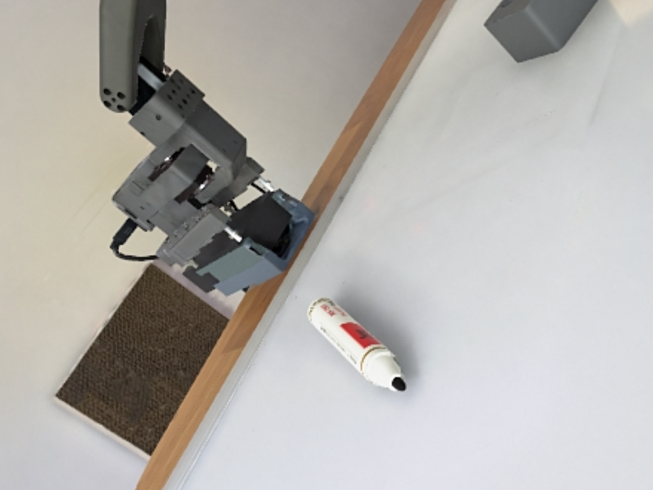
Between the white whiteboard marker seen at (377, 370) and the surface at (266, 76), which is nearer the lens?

The white whiteboard marker seen at (377, 370).

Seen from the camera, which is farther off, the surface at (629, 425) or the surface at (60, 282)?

The surface at (60, 282).

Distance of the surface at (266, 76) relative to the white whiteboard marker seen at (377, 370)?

123.0 centimeters.

